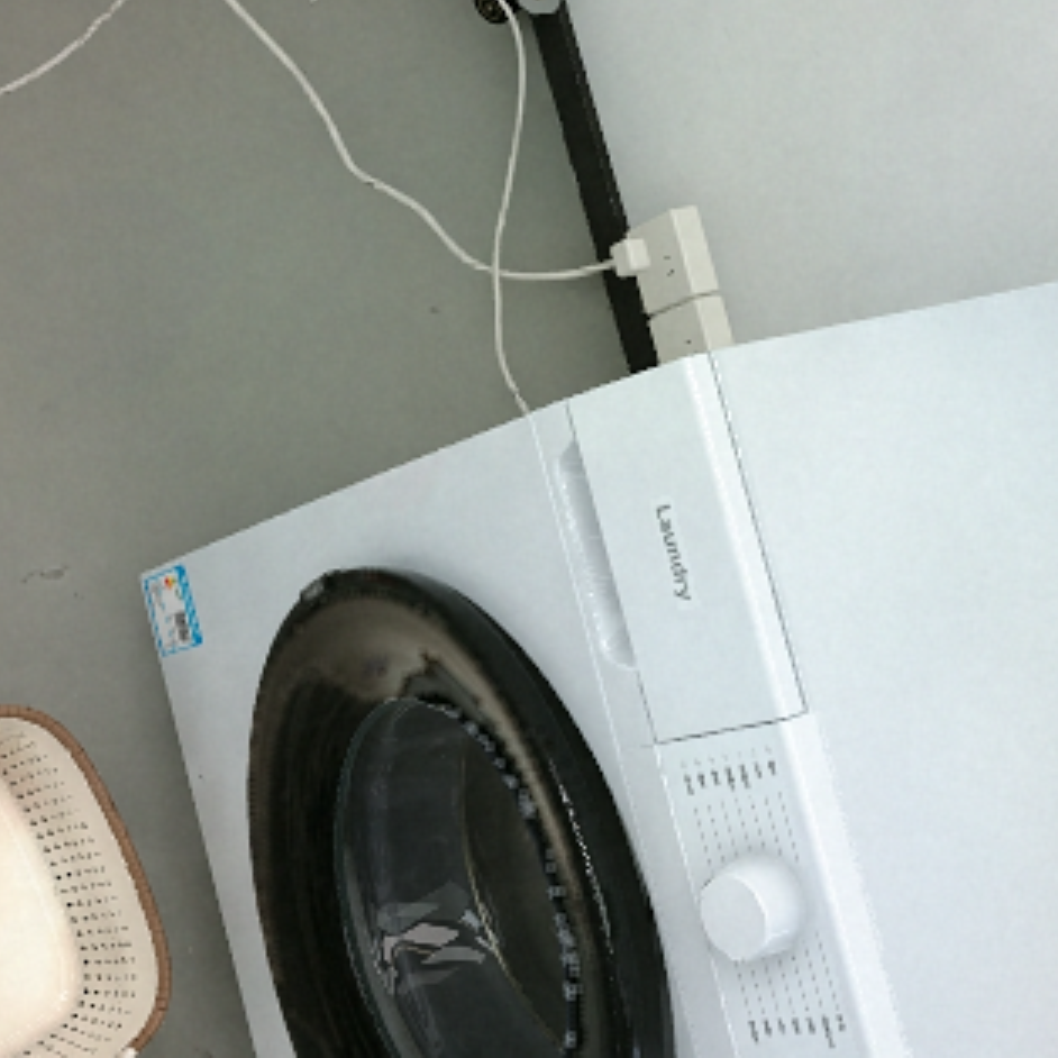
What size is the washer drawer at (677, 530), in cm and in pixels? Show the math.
Actual span ≈ 20.0 cm
Opposite edges: (636, 374), (730, 727)
Span in pixels = √((730 − 636)² + (727 − 374)²) = 365 px
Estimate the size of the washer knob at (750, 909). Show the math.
Actual span ≈ 5.6 cm
Opposite edges: (707, 931), (797, 886)
Span in pixels = √((797 − 707)² + (931 − 886)²) = 101 px
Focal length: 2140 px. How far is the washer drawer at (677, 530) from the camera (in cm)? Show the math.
Depth = focal length × actual span / span in pixels = 2140 × 20.0 / 365 = 117.3 cm
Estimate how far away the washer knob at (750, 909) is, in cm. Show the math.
Depth = focal length × actual span / span in pixels = 2140 × 5.6 / 101 = 118.7 cm
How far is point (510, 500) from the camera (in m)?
1.290
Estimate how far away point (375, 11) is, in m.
2.112
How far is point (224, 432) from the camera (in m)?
1.930
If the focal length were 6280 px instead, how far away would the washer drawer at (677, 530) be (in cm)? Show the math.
Depth = focal length × actual span / span in pixels = 6280 × 20.0 / 365 = 344.1 cm
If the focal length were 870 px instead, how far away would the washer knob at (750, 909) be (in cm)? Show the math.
Depth = focal length × actual span / span in pixels = 870 × 5.6 / 101 = 48.2 cm
